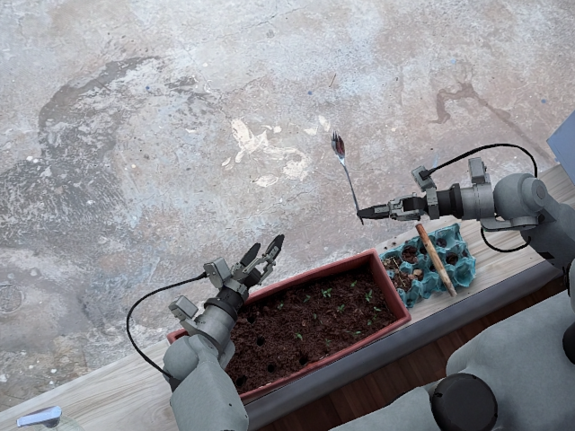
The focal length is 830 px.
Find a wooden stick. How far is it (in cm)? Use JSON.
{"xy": [423, 233], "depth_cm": 200.5}
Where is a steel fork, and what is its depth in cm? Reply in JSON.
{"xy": [337, 148], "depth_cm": 165.9}
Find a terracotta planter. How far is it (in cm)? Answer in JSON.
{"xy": [375, 264], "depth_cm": 184.6}
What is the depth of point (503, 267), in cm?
206.0
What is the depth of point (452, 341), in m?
2.505
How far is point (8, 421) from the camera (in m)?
1.764
